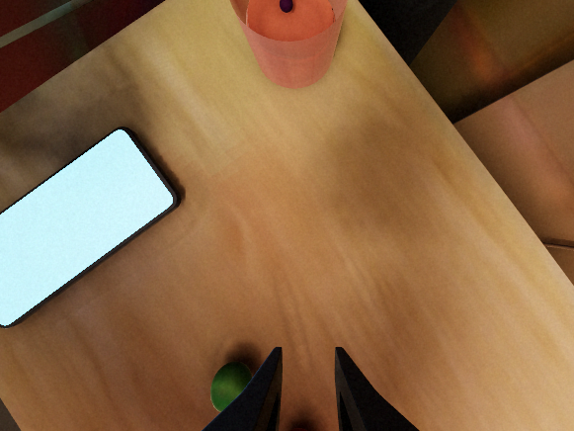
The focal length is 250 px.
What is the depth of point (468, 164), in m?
0.195
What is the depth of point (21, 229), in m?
0.185
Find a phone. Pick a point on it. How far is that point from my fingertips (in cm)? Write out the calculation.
Where the fingertips would meet: pixel (308, 360), depth ≈ 10.5 cm
Phone: pixel (21, 274), depth ≈ 18.3 cm
Forward = object depth - fingertip depth = 18.3 - 10.5 = 7.8 cm
Right of the fingertips ≈ -20.7 cm
Down from the fingertips ≈ -1.1 cm
Total distance = √(forward² + right² + down²) = √(7.8² + (-20.7)² + (-1.1)²) = 22.1 cm
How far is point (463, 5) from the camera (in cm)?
48.8
